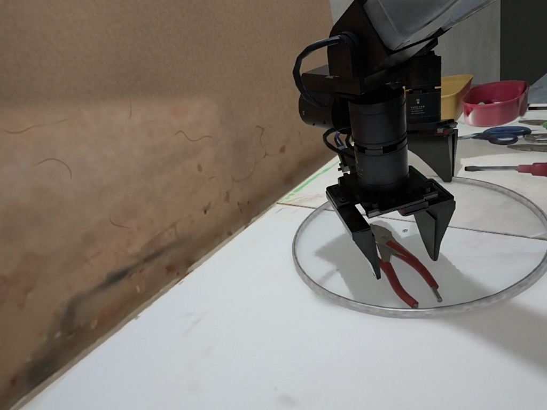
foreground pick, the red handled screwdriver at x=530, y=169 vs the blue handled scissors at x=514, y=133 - the red handled screwdriver
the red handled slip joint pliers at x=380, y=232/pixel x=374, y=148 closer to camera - pixel x=374, y=148
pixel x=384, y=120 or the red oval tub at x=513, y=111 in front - pixel x=384, y=120
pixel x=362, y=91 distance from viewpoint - 38.0 centimetres
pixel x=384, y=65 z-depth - 37.5 centimetres
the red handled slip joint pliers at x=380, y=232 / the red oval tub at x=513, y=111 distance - 49.2 centimetres
